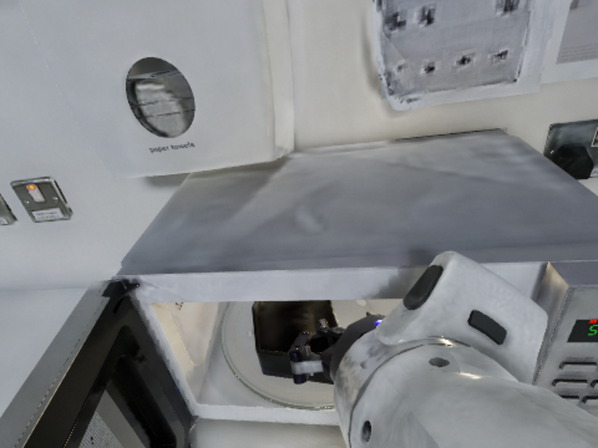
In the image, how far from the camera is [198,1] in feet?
1.036

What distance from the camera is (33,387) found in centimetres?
21.2

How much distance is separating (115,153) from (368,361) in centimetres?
37.4

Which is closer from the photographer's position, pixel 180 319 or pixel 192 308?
pixel 180 319

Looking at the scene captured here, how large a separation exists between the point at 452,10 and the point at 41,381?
536 millimetres

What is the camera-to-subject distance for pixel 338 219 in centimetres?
34.3

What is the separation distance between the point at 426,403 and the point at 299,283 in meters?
0.176

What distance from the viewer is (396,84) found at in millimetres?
462

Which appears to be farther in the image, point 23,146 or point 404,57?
point 23,146

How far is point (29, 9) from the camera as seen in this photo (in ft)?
1.072

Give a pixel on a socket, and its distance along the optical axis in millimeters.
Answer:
[560,132], 496 millimeters

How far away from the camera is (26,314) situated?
65.4cm

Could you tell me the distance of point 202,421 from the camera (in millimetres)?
446

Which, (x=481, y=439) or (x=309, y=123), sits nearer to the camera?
(x=481, y=439)

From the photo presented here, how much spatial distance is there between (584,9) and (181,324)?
0.592m

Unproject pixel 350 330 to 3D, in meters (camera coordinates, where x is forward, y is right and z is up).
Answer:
(0.258, 0.037, -0.077)

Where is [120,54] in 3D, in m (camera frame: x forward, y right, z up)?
(0.338, -0.179, 0.170)

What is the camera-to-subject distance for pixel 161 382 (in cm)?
35.6
